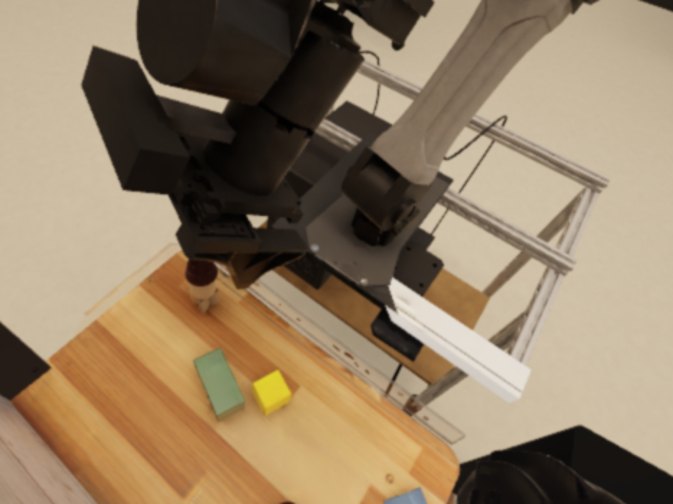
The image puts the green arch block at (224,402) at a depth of 38.4 centimetres.
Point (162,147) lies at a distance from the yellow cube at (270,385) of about 28.8 centimetres.
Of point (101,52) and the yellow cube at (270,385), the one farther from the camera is the yellow cube at (270,385).
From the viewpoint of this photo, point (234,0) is 15.7 centimetres away.
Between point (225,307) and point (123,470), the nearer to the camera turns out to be point (123,470).
